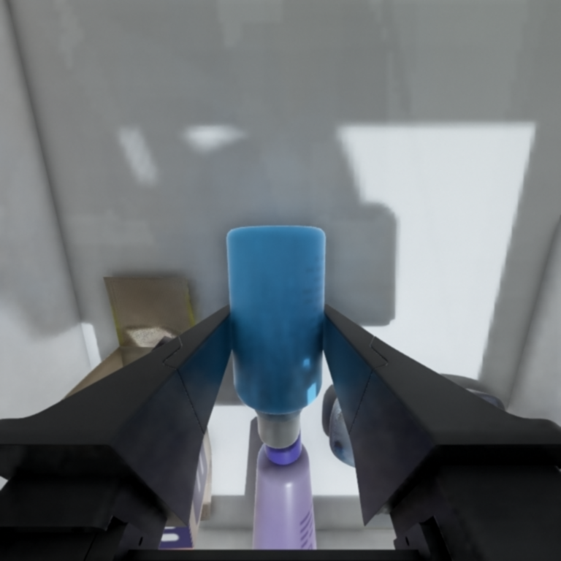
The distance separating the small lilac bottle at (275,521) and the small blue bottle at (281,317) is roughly 5 in.
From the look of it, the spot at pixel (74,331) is 5 in from the camera.
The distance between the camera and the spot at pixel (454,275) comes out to 5 in.
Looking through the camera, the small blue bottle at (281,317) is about 3 in away.
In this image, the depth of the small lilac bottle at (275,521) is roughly 5 in.
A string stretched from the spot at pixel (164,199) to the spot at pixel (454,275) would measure 7 in.
